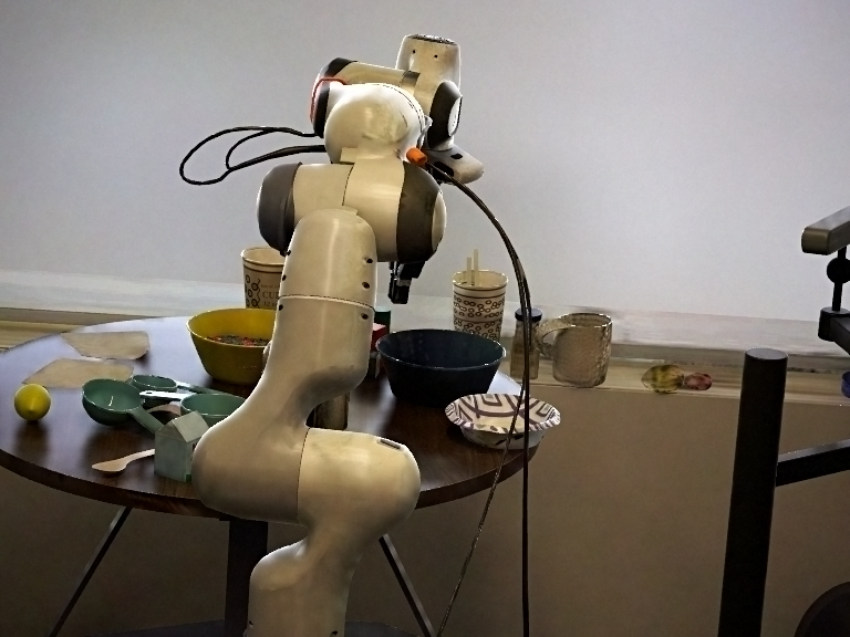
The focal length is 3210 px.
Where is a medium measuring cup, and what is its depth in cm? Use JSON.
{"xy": [112, 397], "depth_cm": 416.2}
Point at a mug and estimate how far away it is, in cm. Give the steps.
Position in the image: (589, 367)
Edge pixels: (537, 350), (610, 350)
Span in the image = 610 - 537 = 73 px
Real span ~ 11.3 cm
Depth = focal length * real span / span in the image = 3210 * 11.3 / 73 = 496.9 cm
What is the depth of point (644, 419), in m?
5.006
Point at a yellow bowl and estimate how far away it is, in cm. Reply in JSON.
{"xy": [224, 353], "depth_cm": 427.7}
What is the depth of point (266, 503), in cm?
354.3
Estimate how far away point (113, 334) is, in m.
4.485
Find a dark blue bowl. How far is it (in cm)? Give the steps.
Position in the image: (445, 366)
Edge pixels: (384, 368), (497, 368)
Span in the image = 497 - 384 = 113 px
Real span ~ 15.1 cm
Depth = focal length * real span / span in the image = 3210 * 15.1 / 113 = 428.9 cm
